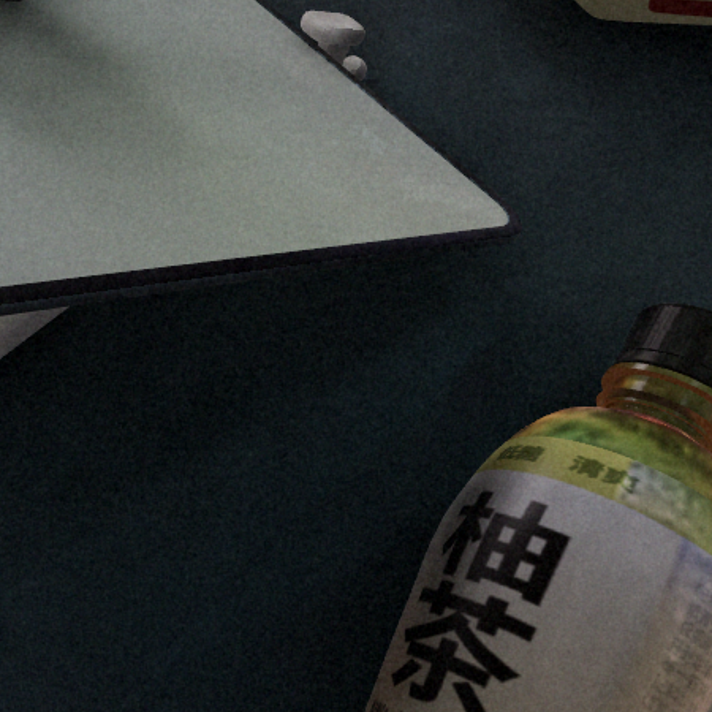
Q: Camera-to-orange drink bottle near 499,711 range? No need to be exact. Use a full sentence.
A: The photo places the orange drink bottle near 499,711 at a depth of 19 cm.
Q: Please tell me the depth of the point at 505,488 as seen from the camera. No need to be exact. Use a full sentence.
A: The point at 505,488 sits 21 cm from the camera.
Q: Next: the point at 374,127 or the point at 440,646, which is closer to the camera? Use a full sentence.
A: Between the point at 374,127 and the point at 440,646, the lens is nearest to the point at 440,646.
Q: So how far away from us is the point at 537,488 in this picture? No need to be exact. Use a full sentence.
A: Looking through the camera, the point at 537,488 is about 21 cm away.
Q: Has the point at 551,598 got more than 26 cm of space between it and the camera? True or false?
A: False.
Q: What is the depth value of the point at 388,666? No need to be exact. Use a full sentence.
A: The distance between the lens and the point at 388,666 is 21 cm.
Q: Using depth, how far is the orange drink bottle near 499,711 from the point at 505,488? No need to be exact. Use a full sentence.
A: A string stretched from the orange drink bottle near 499,711 to the point at 505,488 would measure 5 cm.
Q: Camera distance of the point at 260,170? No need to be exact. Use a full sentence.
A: The point at 260,170 is at a depth of 24 cm.
